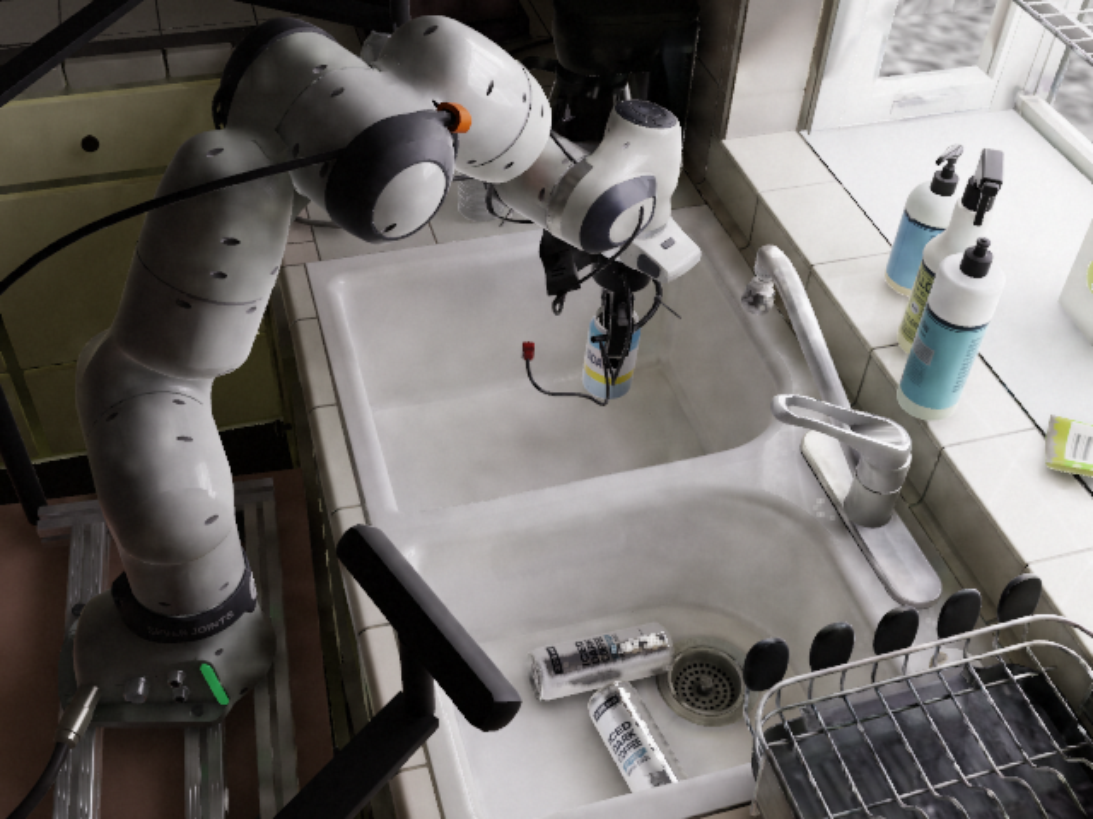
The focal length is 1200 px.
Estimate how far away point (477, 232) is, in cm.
159.1
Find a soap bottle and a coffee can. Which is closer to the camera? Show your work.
Soap bottle: at (969, 311), depth ≈ 113.0 cm
Coffee can: at (615, 717), depth ≈ 124.8 cm
Compare the depths: 113.0 < 124.8
Closer to the camera: soap bottle
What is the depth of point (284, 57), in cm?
92.9
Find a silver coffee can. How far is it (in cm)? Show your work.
Location: (624, 652)
Opposite edges: (528, 677), (672, 643)
Size in pixels = √((672 − 528)² + (677 − 643)²) = 148 px
Real size ≈ 16.3 cm
Distance = focal length × real size ÷ size in pixels = 1200 × 16.3 ÷ 148 = 132.2 cm
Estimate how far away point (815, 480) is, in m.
1.299
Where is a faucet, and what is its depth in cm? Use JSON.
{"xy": [899, 563], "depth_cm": 120.7}
